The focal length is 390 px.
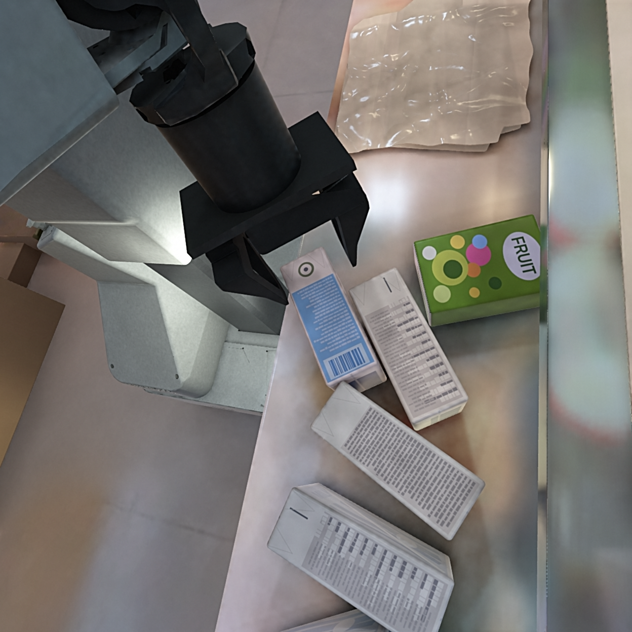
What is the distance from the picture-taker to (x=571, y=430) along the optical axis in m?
0.171

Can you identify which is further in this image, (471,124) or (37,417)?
(37,417)

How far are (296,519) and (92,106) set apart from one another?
23.5cm

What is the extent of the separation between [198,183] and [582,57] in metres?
0.247

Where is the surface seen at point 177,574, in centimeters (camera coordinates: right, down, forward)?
(-37.7, 70.8, 106.3)

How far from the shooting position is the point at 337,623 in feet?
0.826

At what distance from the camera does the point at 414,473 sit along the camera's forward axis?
233 millimetres

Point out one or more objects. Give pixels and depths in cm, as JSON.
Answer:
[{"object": "white carton", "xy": [382, 568], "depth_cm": 22.1}, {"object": "green carton", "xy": [499, 267], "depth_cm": 29.0}]

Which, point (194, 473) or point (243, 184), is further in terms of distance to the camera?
point (194, 473)

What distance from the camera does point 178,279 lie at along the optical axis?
698 millimetres

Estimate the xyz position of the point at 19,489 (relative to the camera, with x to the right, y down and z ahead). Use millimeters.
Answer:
(-983, 577, 1293)

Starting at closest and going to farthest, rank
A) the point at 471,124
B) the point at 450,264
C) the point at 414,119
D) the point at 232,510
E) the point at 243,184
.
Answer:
1. the point at 243,184
2. the point at 450,264
3. the point at 471,124
4. the point at 414,119
5. the point at 232,510

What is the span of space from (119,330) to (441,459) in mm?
826

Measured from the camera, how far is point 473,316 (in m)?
0.310

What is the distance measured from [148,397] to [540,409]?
129.6 centimetres

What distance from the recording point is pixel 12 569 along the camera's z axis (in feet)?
3.942

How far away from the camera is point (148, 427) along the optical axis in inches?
48.90

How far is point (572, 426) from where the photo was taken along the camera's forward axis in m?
0.171
